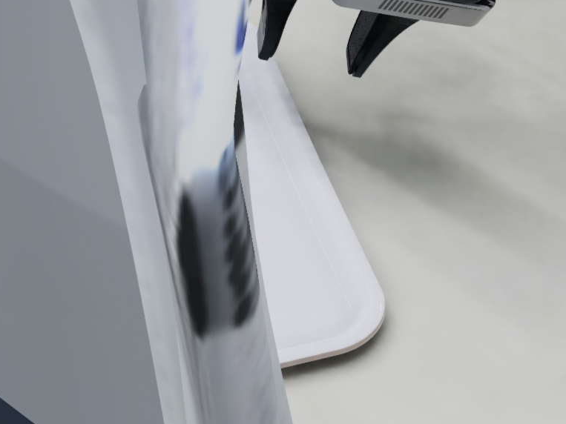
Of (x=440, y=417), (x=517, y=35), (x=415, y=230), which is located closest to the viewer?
(x=440, y=417)

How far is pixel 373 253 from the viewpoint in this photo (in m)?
1.463

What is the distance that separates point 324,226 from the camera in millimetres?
1467

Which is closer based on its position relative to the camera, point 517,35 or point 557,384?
point 557,384

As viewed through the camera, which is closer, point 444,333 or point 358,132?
point 444,333

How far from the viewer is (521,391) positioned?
139.2 centimetres

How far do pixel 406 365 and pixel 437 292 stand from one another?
5.2 cm

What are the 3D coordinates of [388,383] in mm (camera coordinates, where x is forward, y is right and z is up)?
(1397, 50, -82)

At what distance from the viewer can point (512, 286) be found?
1444mm

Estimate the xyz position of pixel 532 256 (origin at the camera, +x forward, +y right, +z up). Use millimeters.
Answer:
(1459, 124, -22)

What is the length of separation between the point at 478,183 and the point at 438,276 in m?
0.072

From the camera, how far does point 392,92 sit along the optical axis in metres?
1.553

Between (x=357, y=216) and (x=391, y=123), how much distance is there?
74 mm

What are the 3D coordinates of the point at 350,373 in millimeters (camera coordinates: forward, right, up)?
(1403, 32, -77)

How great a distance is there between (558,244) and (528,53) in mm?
149

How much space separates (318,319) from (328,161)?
11.9 cm

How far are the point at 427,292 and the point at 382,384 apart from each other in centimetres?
6.6

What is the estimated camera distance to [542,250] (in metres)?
1.462

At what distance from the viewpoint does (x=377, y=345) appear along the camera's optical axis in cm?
141.6

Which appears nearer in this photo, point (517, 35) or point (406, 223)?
point (406, 223)

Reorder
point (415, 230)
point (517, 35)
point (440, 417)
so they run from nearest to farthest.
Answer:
point (440, 417)
point (415, 230)
point (517, 35)

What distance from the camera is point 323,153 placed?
4.985ft

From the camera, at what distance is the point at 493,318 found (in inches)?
56.21
